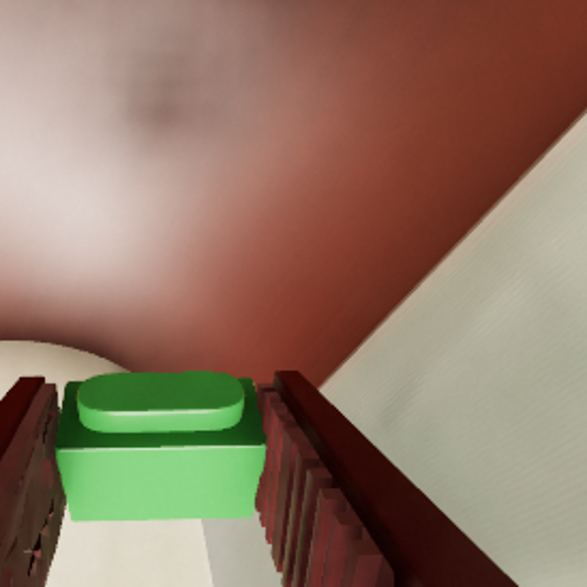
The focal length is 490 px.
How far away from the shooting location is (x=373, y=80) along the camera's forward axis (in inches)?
7.77

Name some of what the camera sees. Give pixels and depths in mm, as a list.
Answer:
- green toy brick (148, 440): 66 mm

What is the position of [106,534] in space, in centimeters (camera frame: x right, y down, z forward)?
(-5.7, 7.4, 13.0)

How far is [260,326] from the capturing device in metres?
0.229

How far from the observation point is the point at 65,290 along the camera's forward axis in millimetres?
190

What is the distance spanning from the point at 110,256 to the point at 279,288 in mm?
73

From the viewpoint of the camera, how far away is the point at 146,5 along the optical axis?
0.163m

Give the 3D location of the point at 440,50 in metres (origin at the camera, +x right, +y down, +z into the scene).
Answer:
(0.039, -0.069, 0.201)

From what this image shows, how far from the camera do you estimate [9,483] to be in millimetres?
41

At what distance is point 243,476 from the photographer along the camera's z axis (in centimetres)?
7.2

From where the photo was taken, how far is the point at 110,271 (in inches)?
7.60

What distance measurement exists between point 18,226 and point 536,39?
18.0 centimetres

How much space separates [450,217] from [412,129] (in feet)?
0.136

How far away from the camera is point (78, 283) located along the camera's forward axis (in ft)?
0.625
